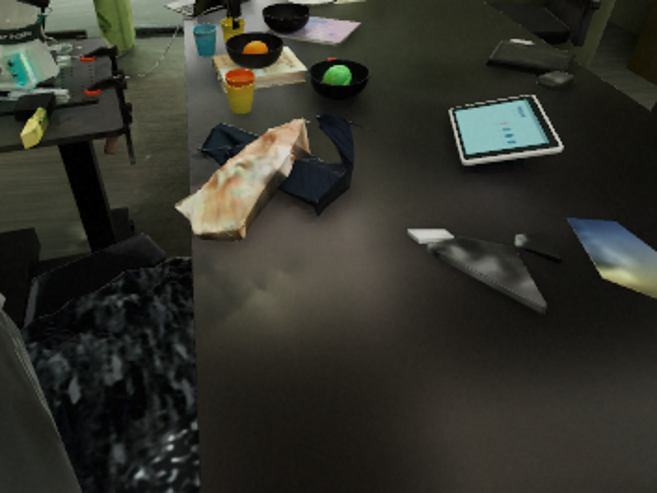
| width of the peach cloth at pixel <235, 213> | 119 millimetres. |
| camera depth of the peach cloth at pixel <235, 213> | 982 millimetres. |
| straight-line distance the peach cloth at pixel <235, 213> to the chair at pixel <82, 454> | 477 millimetres. |
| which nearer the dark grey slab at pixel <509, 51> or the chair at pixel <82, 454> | The chair. |
